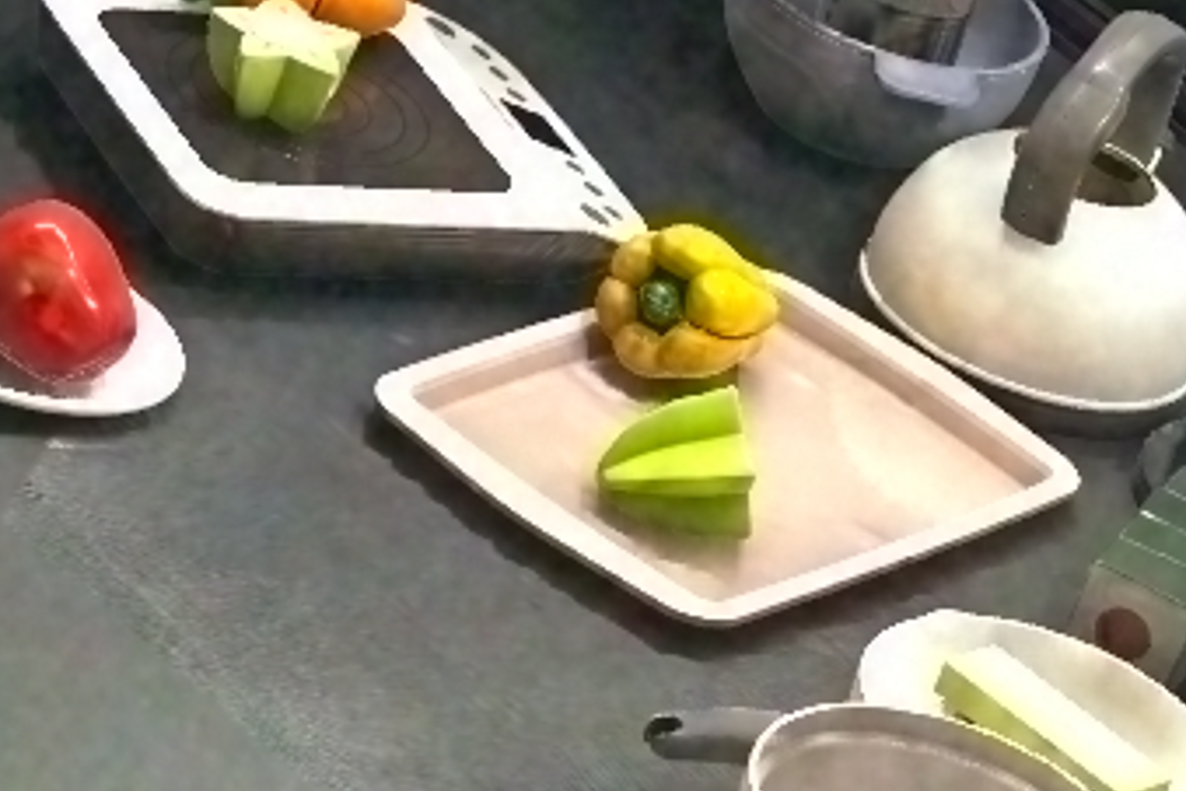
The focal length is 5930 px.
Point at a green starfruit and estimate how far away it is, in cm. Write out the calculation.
Position in the image: (669, 477)
Edges: (602, 491), (751, 459)
Apparent size = √((751 − 602)² + (491 − 459)²) = 152 px
Real size ≈ 4.9 cm
Depth = focal length × real size ÷ apparent size = 5930 × 4.9 ÷ 152 = 191.2 cm
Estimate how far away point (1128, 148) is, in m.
2.04
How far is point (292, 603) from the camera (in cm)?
174.9
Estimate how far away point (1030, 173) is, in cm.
196.5
